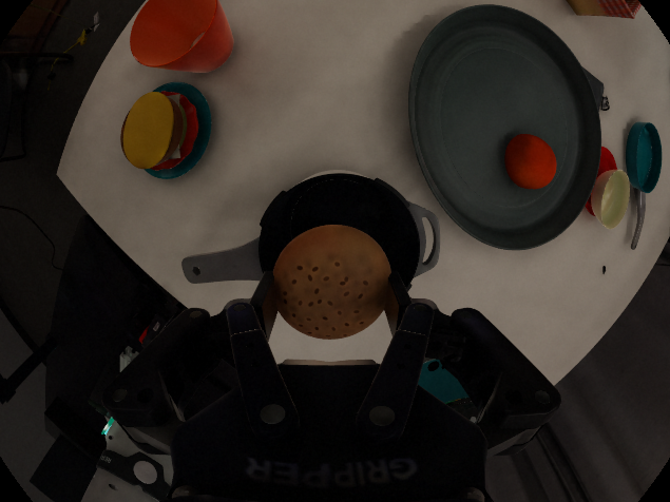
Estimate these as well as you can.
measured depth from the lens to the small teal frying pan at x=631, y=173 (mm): 216
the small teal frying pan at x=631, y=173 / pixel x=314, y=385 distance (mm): 496
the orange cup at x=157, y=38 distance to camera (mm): 147
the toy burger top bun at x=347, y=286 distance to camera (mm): 129
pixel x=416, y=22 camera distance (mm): 187
